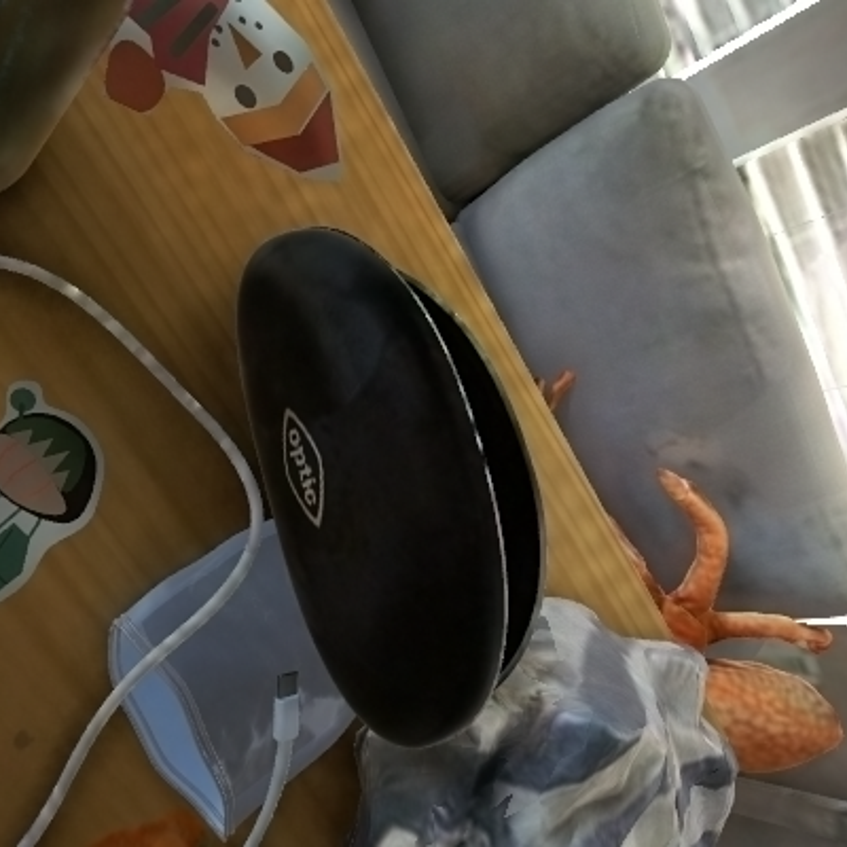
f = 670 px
The black oval case at pixel <375, 572> measures 90 millimetres across.
Judging from the image, the black oval case at pixel <375, 572> is about 142 millimetres long.
The distance from the camera to the black oval case at pixel <375, 572> comes out to 174 millimetres.
